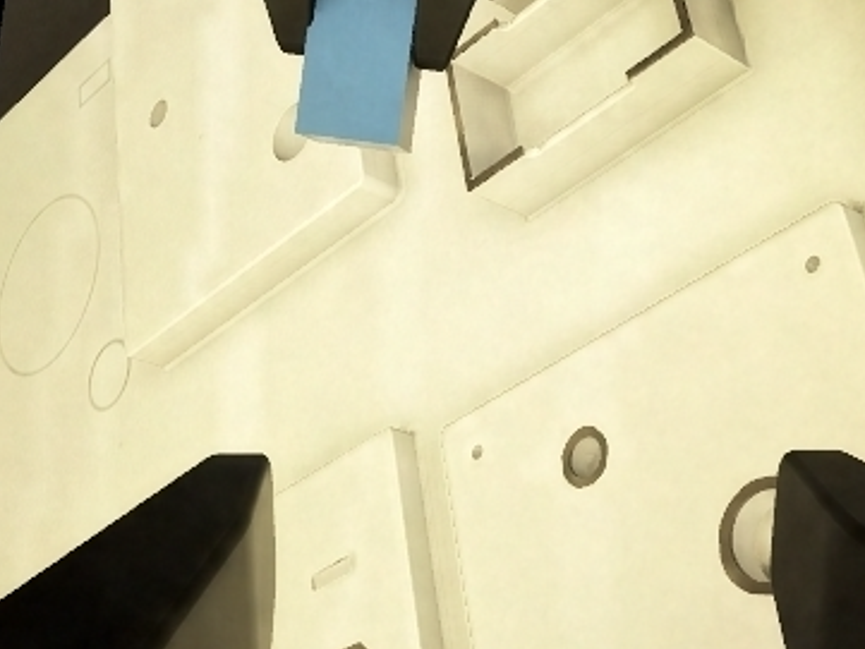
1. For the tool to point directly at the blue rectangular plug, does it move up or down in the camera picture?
up
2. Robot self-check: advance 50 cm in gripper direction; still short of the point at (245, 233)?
nope
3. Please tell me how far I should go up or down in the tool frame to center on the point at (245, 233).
down 8.7 cm
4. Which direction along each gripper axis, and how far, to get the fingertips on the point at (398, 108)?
left 0.9 cm / up 0.9 cm / forward 7.9 cm
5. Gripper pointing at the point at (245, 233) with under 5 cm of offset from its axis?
nope
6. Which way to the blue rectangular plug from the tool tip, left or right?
left
